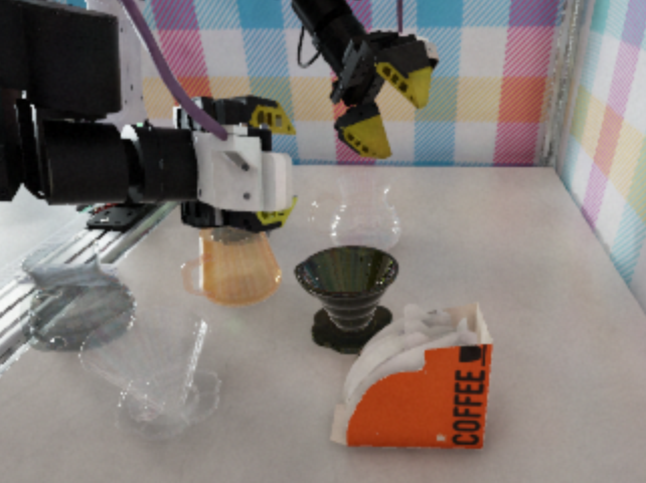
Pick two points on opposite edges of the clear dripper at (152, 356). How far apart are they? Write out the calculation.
True size ≈ 12.3 cm
Opposite edges: (129, 310), (187, 426)
Apparent size = √((187 - 129)² + (426 - 310)²) = 130 px
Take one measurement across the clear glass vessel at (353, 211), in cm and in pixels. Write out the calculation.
True size ≈ 12.4 cm
Opposite edges: (309, 211), (396, 211)
Apparent size = 396 - 309 = 87 px
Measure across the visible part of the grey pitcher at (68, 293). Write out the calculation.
True size ≈ 9.8 cm
Opposite edges: (20, 326), (102, 271)
Apparent size = √((102 - 20)² + (326 - 271)²) = 99 px
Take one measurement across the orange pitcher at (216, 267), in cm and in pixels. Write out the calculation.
True size ≈ 12.1 cm
Opposite edges: (181, 267), (281, 267)
Apparent size = 281 - 181 = 100 px
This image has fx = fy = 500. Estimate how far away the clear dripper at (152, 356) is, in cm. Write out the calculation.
Depth = focal length × true size / apparent size = 500 × 12.3 / 130 = 47.3 cm
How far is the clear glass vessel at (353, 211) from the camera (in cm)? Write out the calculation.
Depth = focal length × true size / apparent size = 500 × 12.4 / 87 = 71.3 cm
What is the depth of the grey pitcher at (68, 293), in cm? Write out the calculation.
Depth = focal length × true size / apparent size = 500 × 9.8 / 99 = 49.5 cm
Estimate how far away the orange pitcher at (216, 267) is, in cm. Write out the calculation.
Depth = focal length × true size / apparent size = 500 × 12.1 / 100 = 60.5 cm
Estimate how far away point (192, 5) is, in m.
0.99
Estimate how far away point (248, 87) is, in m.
1.07
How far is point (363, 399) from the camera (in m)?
0.41
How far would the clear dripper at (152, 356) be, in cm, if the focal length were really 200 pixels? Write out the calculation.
Depth = focal length × true size / apparent size = 200 × 12.3 / 130 = 18.9 cm
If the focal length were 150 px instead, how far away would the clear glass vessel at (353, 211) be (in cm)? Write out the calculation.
Depth = focal length × true size / apparent size = 150 × 12.4 / 87 = 21.4 cm
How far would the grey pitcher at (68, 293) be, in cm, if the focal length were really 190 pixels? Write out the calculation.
Depth = focal length × true size / apparent size = 190 × 9.8 / 99 = 18.8 cm
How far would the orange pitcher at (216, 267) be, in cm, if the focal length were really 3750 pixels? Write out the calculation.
Depth = focal length × true size / apparent size = 3750 × 12.1 / 100 = 453.8 cm
